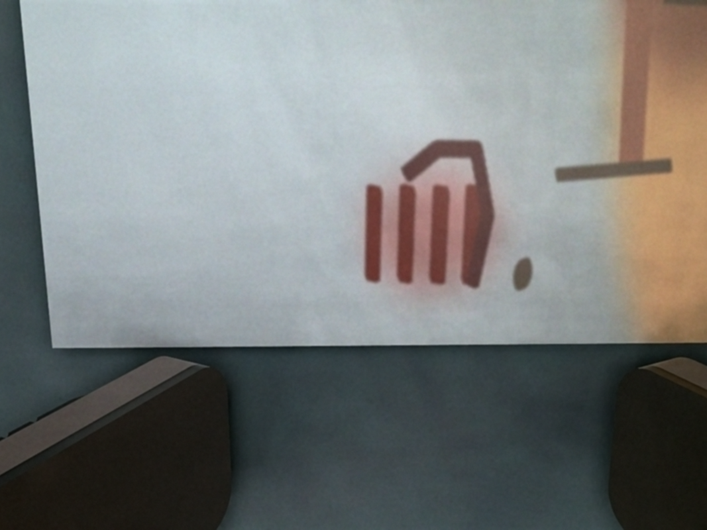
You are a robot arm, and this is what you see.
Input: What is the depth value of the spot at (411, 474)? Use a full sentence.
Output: Seen from the camera, the spot at (411, 474) lies at a depth of 12.0 cm.
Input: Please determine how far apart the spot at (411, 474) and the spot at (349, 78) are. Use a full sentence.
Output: distance from the spot at (411, 474) to the spot at (349, 78) is roughly 5.1 cm
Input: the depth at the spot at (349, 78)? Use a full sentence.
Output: The distance from the camera to the spot at (349, 78) comes out to 10.3 cm.
